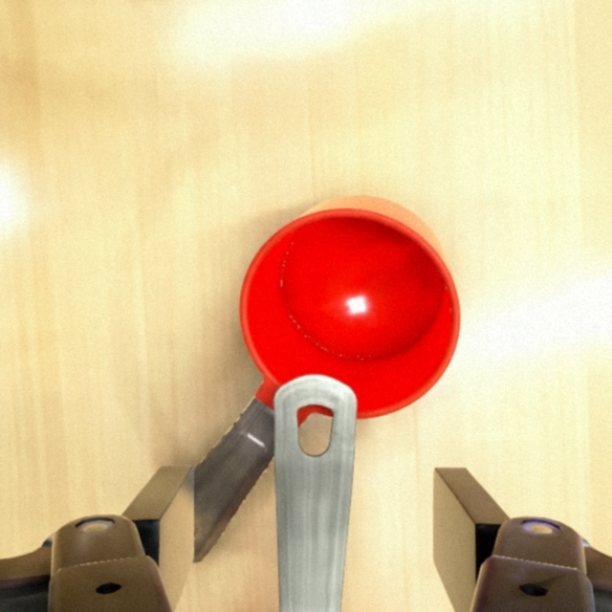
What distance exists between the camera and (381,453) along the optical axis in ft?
0.636

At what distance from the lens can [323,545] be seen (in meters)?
0.152

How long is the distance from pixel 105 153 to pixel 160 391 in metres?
0.073

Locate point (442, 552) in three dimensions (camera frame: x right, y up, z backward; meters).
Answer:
(0.028, -0.050, -0.130)

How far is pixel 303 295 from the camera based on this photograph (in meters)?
0.186

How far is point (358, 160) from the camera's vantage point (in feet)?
0.621

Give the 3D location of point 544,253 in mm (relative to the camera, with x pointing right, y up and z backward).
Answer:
(71, 16, -191)

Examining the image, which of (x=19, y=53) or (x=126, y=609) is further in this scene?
(x=19, y=53)

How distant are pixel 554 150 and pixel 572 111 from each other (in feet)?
0.041

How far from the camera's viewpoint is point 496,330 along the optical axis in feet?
0.629

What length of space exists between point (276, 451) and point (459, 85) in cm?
11.8

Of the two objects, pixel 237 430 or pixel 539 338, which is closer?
pixel 237 430

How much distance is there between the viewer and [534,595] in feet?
0.227

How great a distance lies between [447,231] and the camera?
190 millimetres

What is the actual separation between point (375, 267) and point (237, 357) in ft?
0.163

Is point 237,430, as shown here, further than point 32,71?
No

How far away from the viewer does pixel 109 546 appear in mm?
88

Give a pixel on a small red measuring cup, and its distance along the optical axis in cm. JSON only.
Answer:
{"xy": [321, 315], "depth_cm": 18.7}
